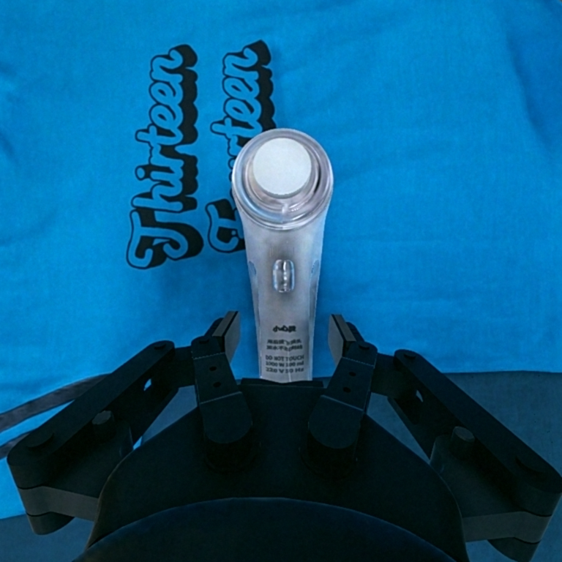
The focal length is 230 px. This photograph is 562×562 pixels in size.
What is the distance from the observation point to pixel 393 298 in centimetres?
21.5

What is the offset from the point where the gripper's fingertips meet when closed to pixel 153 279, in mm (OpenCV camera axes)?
(-123, -32, 66)

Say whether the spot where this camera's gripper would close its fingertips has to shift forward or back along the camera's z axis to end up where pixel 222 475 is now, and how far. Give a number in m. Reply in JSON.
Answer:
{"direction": "back", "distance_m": 0.100}

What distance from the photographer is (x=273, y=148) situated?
0.387 ft

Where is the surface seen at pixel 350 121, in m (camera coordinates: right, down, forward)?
(0.065, -0.149, 0.218)

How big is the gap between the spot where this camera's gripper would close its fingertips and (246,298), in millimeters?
74

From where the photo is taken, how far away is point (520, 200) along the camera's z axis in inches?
8.32

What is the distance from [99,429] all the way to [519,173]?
0.333 m

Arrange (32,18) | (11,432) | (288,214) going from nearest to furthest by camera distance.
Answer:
1. (288,214)
2. (11,432)
3. (32,18)

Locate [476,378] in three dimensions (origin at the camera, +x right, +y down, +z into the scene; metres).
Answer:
(0.180, 0.090, 0.215)

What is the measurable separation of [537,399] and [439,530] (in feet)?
0.882

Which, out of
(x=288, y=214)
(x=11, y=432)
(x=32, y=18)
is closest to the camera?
(x=288, y=214)

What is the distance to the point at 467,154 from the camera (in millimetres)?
209

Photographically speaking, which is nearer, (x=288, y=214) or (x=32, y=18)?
(x=288, y=214)

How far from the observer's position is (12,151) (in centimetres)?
23.5

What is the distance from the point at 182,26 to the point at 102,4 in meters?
0.087

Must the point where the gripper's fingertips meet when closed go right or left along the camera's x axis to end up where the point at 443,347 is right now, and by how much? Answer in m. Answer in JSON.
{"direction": "right", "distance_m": 0.148}

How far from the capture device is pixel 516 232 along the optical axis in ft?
0.696

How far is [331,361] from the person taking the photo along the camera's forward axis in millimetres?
213

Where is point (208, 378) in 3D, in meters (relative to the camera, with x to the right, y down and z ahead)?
(-0.024, 0.033, 0.079)

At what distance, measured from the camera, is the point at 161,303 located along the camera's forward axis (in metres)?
0.223

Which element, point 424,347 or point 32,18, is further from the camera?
point 32,18

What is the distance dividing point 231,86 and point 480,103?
0.765 feet

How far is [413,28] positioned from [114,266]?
36.4cm

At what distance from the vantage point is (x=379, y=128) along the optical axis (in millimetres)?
214

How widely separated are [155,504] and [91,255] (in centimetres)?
24.8
